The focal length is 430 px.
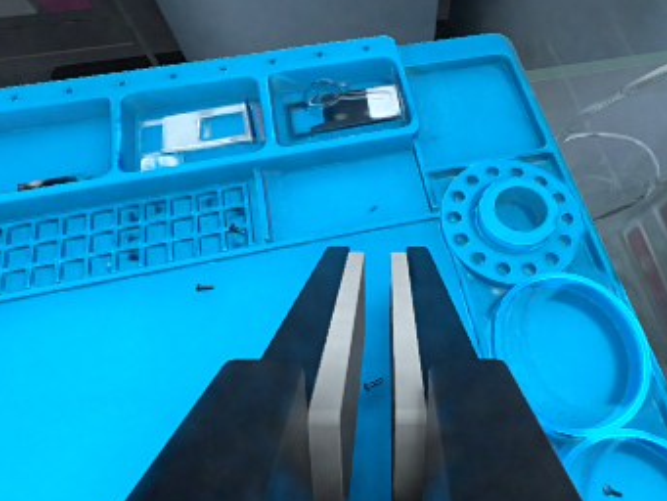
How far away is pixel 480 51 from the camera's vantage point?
0.465 ft

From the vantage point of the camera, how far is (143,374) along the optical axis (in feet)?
0.370

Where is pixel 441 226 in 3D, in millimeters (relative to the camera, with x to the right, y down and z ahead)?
(32, -7, 118)

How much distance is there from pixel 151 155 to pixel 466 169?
95 mm

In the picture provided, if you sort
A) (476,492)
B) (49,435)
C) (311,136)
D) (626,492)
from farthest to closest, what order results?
(311,136), (49,435), (626,492), (476,492)

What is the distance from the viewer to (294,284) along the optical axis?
0.387 ft

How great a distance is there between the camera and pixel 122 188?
13.2 centimetres

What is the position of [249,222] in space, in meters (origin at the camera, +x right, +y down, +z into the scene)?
(-0.021, -0.007, 0.126)

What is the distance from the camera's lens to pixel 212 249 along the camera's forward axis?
126 mm

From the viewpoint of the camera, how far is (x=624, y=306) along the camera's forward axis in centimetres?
9.6

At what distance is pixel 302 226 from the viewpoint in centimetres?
12.6

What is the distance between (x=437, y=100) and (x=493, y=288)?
6.7cm

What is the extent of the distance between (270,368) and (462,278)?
8.4 cm

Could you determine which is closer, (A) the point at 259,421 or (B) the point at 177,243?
(A) the point at 259,421

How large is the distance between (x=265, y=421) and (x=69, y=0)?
1.225 meters

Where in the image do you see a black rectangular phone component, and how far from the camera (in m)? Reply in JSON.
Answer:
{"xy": [370, 108], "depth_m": 0.138}

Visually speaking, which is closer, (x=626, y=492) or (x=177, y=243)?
(x=626, y=492)

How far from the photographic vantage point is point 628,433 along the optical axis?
0.276 feet
